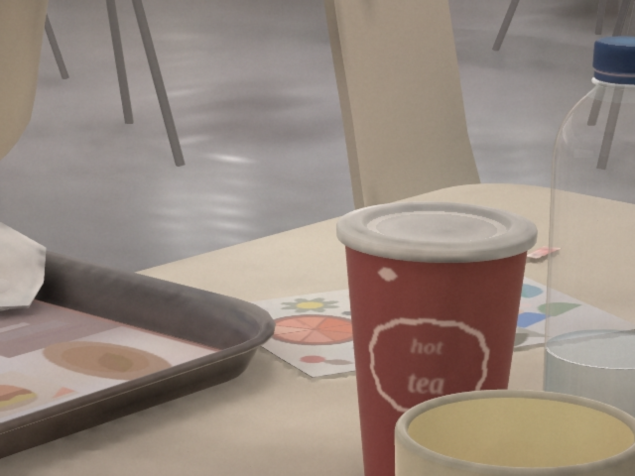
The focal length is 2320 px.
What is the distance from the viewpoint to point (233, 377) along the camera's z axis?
1227 millimetres

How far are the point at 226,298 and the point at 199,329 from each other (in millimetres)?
24

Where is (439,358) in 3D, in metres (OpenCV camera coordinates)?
(0.055, 0.054, 1.041)

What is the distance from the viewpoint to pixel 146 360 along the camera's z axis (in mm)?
1246

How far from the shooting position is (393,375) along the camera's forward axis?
41.35 inches

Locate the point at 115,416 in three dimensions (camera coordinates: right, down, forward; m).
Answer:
(-0.101, 0.089, 1.160)

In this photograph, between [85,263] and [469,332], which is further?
[85,263]

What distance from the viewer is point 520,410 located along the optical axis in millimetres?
894

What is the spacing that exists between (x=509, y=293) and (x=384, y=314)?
0.189ft

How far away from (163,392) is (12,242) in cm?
22.5

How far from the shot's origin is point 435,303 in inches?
40.64

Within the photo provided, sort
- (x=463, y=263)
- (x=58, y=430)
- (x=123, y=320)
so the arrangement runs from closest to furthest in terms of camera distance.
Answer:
(x=463, y=263), (x=58, y=430), (x=123, y=320)

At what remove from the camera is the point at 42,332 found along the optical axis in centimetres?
129.2

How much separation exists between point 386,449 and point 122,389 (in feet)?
0.504

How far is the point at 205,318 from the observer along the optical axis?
1.293 metres

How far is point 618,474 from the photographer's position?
32.34 inches

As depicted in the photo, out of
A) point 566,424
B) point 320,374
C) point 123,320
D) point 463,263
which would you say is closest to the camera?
point 566,424

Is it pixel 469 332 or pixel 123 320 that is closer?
pixel 469 332

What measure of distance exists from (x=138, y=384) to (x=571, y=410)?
0.327 metres

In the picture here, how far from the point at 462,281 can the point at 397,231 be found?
4.6 centimetres

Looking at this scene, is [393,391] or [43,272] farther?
[43,272]

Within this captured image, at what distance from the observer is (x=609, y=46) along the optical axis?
1044 mm

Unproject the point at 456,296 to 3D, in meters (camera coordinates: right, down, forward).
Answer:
(0.062, 0.026, 1.032)
